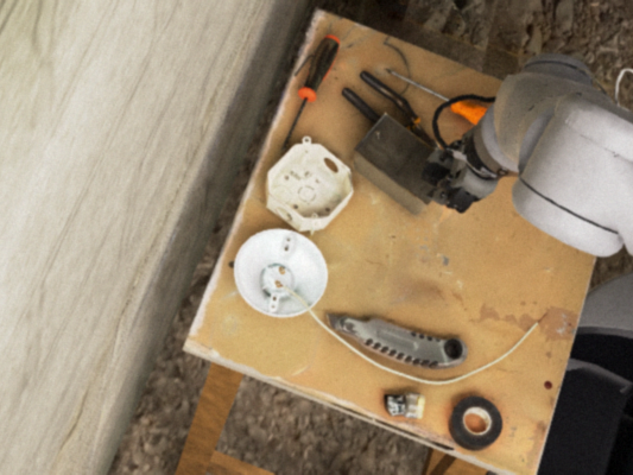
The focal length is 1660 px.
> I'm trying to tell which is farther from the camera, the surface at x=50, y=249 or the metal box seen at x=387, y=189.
the metal box seen at x=387, y=189
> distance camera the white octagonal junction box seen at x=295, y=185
roughly 195 cm
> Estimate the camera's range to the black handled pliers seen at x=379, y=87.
roughly 201 cm
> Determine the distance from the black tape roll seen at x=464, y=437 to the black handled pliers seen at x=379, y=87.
roughly 45 cm
